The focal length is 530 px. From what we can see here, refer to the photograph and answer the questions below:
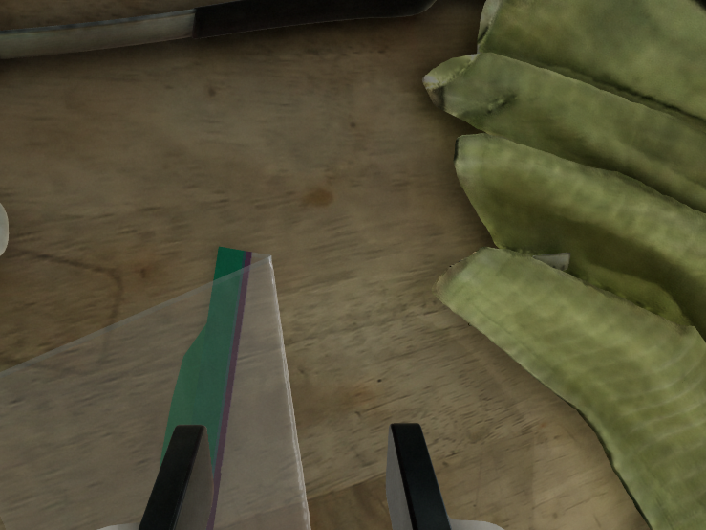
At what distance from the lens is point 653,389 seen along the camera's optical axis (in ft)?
0.78

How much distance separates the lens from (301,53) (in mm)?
243

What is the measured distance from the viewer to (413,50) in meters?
0.27

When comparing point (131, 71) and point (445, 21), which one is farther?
point (445, 21)

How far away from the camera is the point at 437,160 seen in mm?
262

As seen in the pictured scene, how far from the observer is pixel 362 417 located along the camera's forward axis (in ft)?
0.75

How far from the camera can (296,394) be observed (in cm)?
22.0

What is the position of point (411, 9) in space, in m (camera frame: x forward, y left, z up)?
(0.254, -0.027, 0.122)

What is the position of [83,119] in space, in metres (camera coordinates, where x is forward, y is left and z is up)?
(0.203, 0.108, 0.058)

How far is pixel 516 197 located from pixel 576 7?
9.6 cm

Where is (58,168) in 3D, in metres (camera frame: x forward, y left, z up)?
(0.197, 0.115, 0.038)

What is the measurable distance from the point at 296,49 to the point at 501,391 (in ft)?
0.61

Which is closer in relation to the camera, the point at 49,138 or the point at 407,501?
the point at 407,501

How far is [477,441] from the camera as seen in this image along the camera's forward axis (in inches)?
9.78

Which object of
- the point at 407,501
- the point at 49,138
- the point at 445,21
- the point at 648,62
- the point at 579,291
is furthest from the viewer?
the point at 445,21

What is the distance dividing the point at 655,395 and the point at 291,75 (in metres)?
0.21

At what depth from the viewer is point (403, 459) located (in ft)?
0.36

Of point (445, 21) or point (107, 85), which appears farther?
point (445, 21)

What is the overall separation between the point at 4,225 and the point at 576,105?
9.04 inches

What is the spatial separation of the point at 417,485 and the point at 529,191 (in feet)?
0.54

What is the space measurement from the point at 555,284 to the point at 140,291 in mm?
165

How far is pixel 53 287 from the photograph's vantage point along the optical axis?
0.628 feet

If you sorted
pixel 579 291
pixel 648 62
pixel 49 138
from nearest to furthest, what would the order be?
pixel 49 138, pixel 579 291, pixel 648 62
